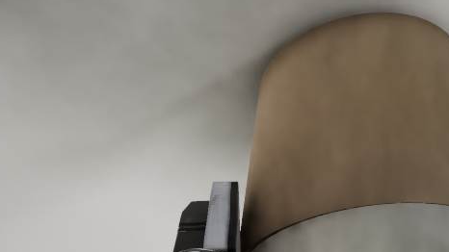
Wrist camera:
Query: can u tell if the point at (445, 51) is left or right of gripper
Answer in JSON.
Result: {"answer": "right"}
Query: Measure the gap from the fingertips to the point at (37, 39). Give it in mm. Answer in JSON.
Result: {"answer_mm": 99}
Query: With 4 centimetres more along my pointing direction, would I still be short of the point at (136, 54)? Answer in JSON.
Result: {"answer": false}
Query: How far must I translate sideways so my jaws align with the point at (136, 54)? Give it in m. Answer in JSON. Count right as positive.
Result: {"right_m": -0.06}
